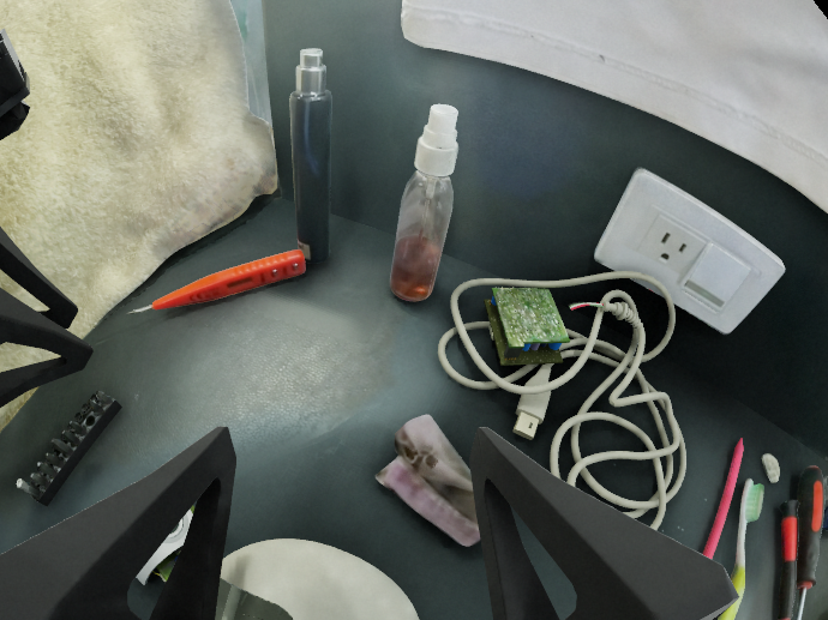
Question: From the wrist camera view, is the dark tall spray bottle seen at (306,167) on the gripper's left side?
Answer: yes

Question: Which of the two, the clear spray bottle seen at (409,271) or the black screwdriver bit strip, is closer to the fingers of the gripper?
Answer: The answer is the clear spray bottle.

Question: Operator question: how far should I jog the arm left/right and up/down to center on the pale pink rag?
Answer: Needs 4.3 centimeters right and 6.9 centimeters down to point at the pale pink rag.

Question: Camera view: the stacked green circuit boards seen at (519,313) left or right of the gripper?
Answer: Right, I think.

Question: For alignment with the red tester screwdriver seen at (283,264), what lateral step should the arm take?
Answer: It comes to 5.1 centimeters left.

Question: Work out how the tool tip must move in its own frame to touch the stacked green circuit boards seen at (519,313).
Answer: In the end effector's own frame, reaching the stacked green circuit boards seen at (519,313) takes a move of 10.0 centimeters right, 1.9 centimeters down and 12.7 centimeters forward.

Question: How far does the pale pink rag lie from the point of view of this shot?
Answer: It's roughly 18.1 centimeters from the lens.

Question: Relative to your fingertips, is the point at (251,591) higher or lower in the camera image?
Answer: The point at (251,591) is lower in the camera image.

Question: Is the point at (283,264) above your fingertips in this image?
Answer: Yes.

